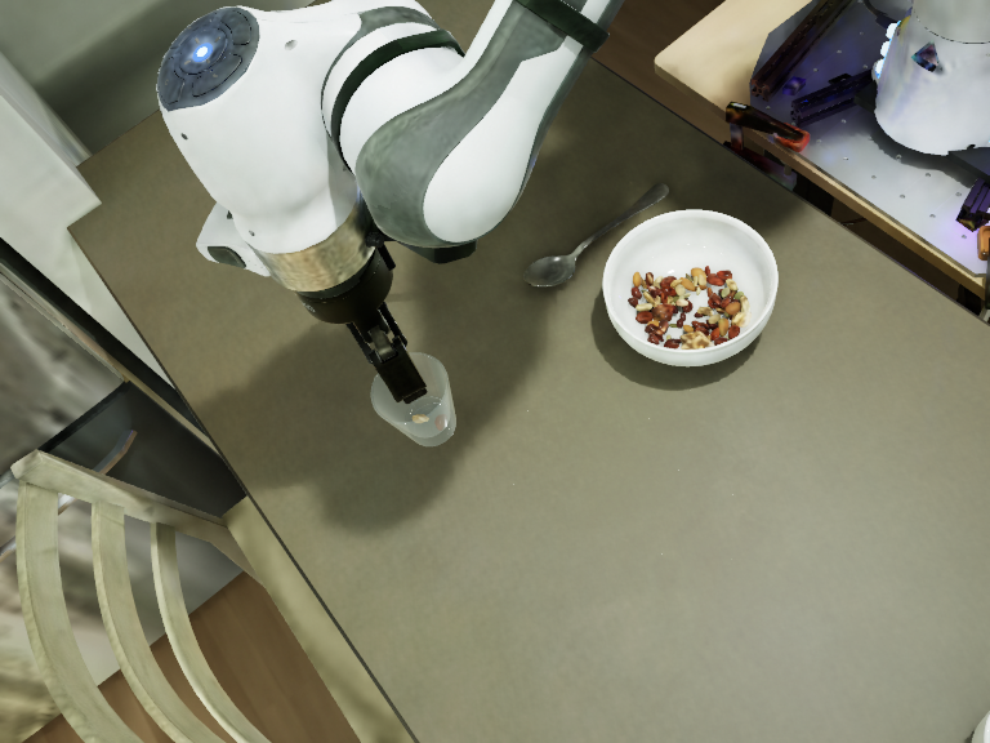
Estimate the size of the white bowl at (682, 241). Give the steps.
Real span ≈ 16.2 cm
Edge pixels: (603, 288), (777, 288)
Span in the image = 777 - 603 = 174 px
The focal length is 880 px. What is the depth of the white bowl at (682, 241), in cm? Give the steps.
Depth = focal length × real span / span in the image = 880 × 16.2 / 174 = 81.9 cm
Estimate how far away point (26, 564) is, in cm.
91.9
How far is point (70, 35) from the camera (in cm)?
171.2
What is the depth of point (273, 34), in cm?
48.8
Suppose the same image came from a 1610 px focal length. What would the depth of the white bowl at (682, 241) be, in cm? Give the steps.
Depth = focal length × real span / span in the image = 1610 × 16.2 / 174 = 149.9 cm
